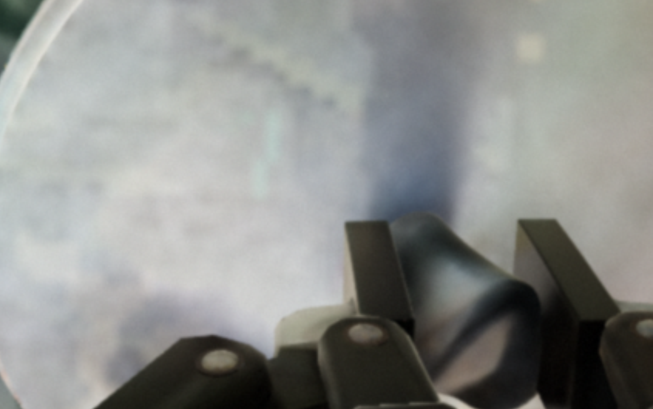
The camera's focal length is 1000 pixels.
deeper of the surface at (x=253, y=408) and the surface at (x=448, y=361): surface at (x=448, y=361)
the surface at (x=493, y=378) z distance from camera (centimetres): 15
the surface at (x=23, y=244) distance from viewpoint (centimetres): 16
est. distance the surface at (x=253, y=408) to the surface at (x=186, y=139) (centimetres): 5
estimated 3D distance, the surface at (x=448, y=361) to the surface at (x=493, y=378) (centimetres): 1
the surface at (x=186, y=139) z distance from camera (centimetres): 16
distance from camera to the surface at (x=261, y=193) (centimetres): 16
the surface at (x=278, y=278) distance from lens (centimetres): 17
